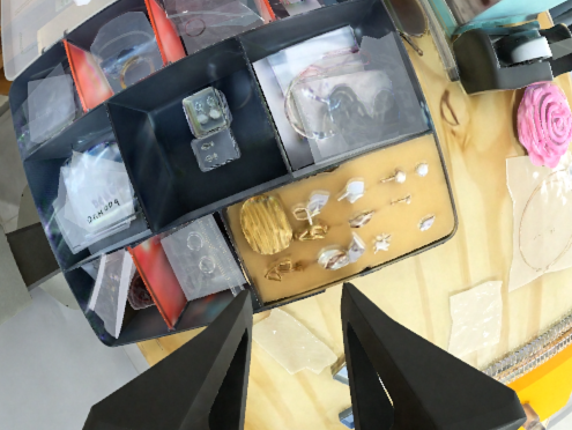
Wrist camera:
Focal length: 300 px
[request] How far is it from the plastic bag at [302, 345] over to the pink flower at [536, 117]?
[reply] About 0.237m, straight-line.
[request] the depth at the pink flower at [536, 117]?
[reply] Depth: 0.152m.
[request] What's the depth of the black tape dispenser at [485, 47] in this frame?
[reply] It's about 0.133m away.
